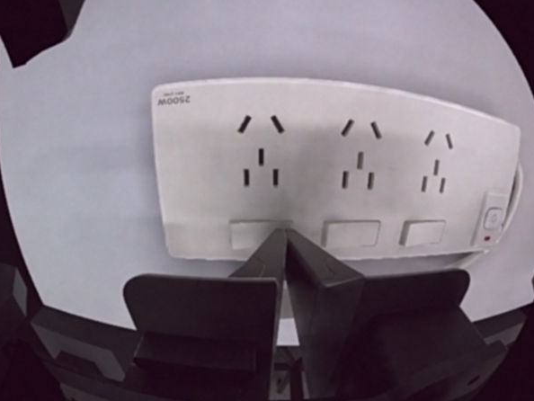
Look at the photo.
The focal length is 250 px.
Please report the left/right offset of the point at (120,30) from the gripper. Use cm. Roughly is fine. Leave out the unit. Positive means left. 9
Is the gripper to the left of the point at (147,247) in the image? nope
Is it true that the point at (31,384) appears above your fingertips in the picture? nope
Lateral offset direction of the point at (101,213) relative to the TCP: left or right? left
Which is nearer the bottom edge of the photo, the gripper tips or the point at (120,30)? the gripper tips
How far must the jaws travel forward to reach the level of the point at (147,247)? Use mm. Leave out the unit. 28
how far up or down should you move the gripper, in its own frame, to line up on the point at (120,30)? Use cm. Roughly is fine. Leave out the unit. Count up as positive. 11
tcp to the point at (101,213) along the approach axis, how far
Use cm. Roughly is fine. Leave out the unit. 3
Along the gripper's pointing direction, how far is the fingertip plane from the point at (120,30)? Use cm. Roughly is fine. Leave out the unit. 3
